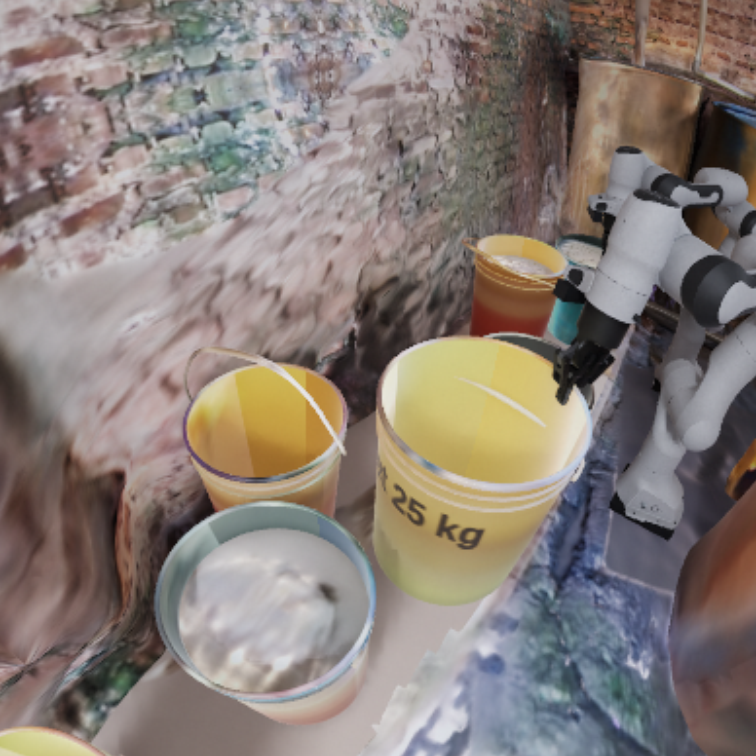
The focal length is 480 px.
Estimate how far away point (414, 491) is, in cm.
61.0
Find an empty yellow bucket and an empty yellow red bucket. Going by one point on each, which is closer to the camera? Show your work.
Empty yellow bucket: at (482, 396), depth ≈ 82.2 cm
Empty yellow red bucket: at (273, 447), depth ≈ 111.8 cm
Depths: 82.2 < 111.8
Closer: empty yellow bucket
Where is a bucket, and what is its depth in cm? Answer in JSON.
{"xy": [287, 604], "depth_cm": 63.6}
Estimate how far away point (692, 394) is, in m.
0.80
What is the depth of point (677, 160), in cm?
148.2
